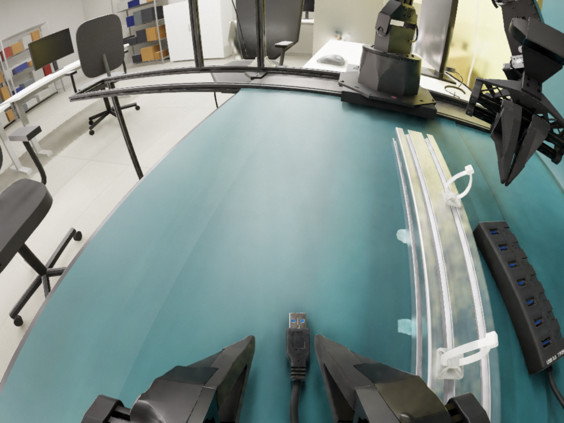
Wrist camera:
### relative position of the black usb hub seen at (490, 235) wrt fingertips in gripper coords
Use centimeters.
right 20.8, up 4.5, forward 6.9

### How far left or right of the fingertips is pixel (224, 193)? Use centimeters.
left 6.3

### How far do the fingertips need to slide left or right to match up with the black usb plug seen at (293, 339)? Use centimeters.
right 0.6

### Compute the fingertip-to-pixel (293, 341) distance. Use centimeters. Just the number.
1.6

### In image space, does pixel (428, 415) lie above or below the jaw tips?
below

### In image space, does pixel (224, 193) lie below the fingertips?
no

